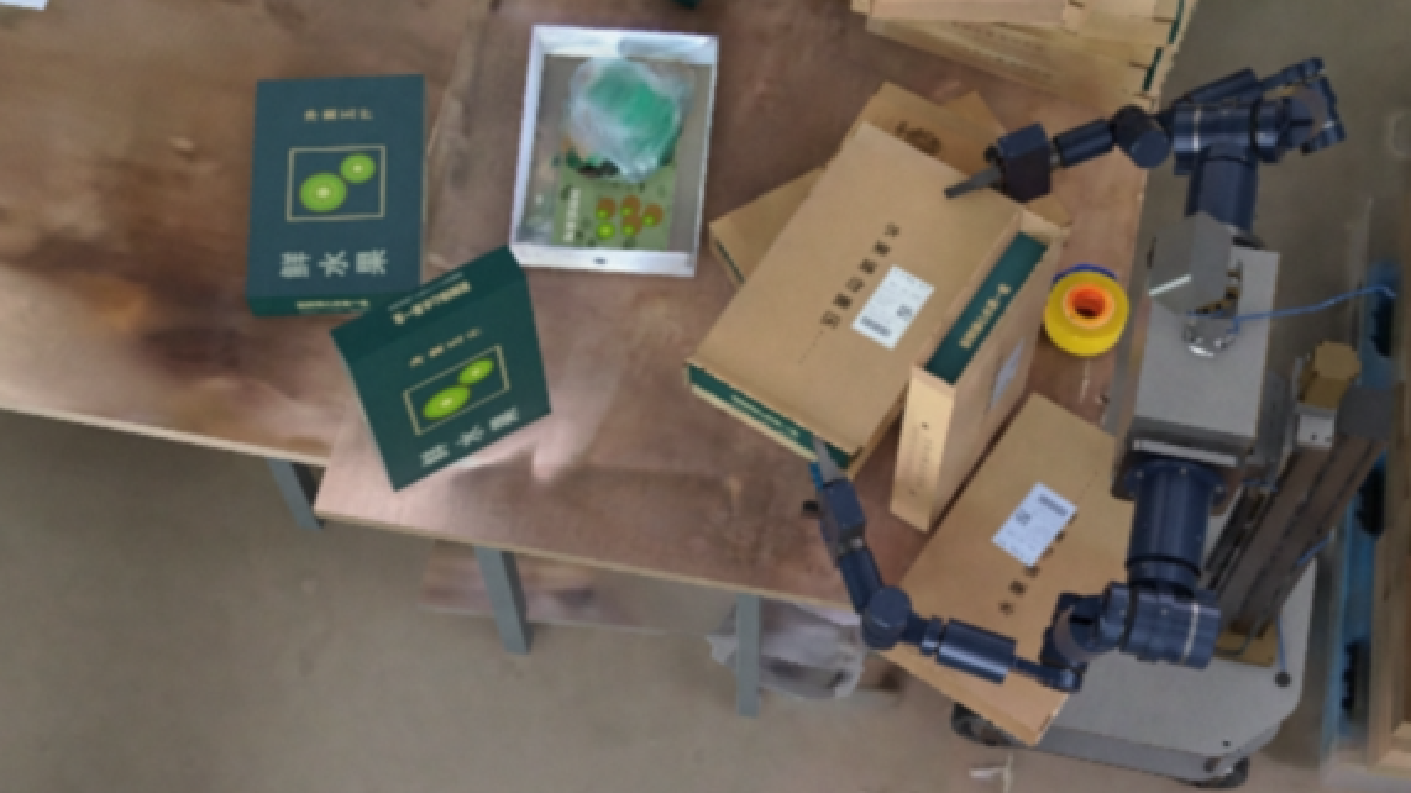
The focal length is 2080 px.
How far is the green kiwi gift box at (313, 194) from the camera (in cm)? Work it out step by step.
Real span: about 30.5 cm
Edges: (249, 193), (427, 196)
Span in the image = sqrt((427 - 249)^2 + (196 - 193)^2) = 178 px
Distance = focal length * real span / span in the image = 2080 * 30.5 / 178 = 356.4 cm
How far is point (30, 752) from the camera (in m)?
4.048
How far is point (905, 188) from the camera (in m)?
3.362
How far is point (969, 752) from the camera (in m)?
4.020
